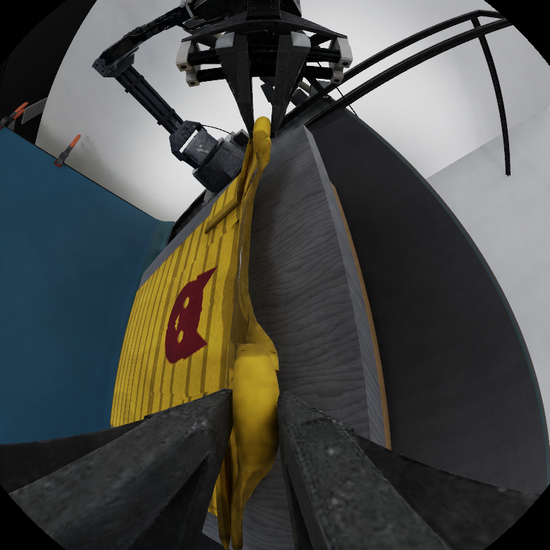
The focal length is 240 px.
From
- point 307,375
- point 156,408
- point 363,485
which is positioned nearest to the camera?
point 363,485

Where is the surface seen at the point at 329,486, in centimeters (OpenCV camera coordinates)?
(0.6, 2.5, 2.0)

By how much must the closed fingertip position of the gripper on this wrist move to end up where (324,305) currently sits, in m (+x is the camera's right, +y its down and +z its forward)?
(0.033, -0.024, 0.058)

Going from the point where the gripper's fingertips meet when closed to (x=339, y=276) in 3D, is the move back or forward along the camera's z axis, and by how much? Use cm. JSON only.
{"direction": "forward", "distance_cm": 5.9}

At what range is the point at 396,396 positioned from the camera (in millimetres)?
156

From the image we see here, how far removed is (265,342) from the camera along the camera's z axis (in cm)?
7.9

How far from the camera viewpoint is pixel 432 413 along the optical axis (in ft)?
0.424

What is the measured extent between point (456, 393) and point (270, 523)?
0.495ft

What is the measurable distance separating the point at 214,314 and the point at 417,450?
198 millimetres

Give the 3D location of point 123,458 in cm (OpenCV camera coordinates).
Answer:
(-2.1, 2.6, 2.2)

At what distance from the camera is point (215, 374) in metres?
0.154

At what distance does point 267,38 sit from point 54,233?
738mm

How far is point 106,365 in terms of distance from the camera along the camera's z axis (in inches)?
18.70

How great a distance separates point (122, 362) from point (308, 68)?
0.513 metres

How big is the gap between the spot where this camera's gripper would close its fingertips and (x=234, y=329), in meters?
0.062

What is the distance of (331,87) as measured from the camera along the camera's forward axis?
1.629 ft

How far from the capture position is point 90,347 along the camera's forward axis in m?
0.464

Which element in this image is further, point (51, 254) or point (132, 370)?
point (51, 254)

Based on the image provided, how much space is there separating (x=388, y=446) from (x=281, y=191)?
0.777 feet

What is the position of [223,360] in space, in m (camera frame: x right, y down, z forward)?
(-0.035, 0.059, 0.154)

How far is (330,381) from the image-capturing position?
0.103m

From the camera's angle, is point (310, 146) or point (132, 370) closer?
point (310, 146)

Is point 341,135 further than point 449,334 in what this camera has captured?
Yes

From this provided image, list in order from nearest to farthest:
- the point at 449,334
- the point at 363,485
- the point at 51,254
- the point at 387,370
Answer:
the point at 363,485 → the point at 449,334 → the point at 387,370 → the point at 51,254

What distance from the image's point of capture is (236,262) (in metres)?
0.198

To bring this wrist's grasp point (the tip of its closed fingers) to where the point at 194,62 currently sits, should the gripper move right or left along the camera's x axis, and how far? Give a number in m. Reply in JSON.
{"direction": "left", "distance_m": 0.064}

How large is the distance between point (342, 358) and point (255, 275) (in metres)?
0.099
